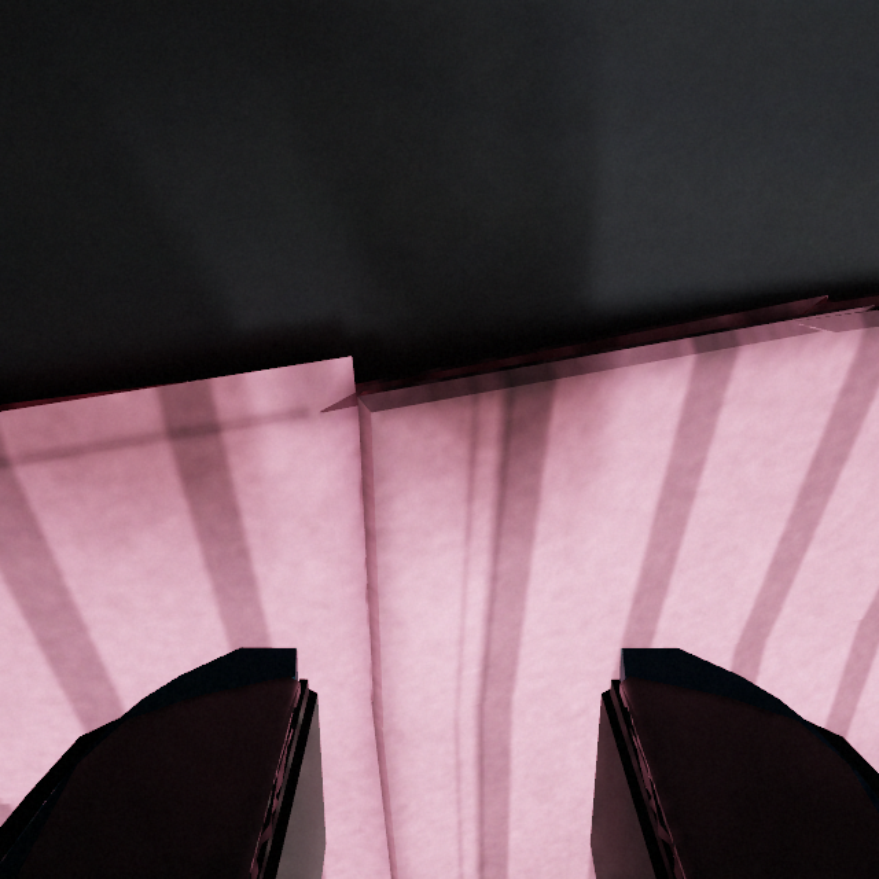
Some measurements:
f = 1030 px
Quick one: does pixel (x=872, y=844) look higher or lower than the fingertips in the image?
Lower
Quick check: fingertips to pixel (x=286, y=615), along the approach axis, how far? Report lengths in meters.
0.046 m
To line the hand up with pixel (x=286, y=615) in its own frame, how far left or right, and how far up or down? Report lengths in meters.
Left: 0.026 m, down: 0.015 m
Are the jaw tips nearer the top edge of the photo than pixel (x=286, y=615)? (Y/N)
N
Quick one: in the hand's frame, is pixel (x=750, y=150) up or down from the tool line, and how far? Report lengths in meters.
Up: 0.055 m
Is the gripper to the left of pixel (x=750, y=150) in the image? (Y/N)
Y
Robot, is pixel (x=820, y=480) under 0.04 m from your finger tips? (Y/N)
N
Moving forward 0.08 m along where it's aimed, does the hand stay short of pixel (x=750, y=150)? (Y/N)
N
